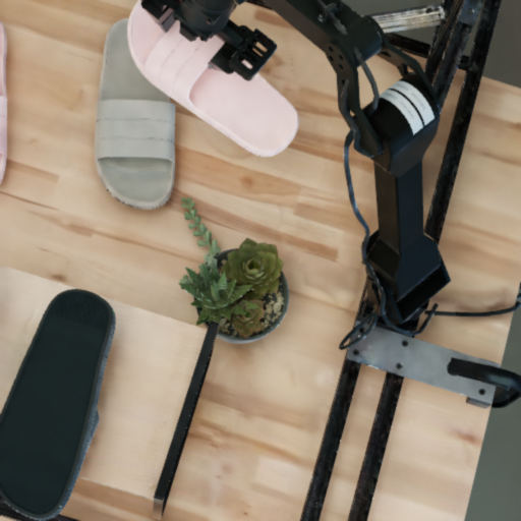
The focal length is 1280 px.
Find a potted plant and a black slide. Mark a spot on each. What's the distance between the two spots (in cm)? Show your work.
Potted plant: at (249, 308), depth ≈ 150.4 cm
Black slide: at (37, 457), depth ≈ 129.1 cm
Difference across the image ≈ 25.6 cm
Depth difference = 150.4 − 129.1 = 21.3 cm
Distance = √(difference across the image² + depth difference²) = √(25.6² + 21.3²) = 33.3 cm
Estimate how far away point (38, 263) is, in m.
1.571
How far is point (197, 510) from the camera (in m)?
1.501
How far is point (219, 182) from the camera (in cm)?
163.0
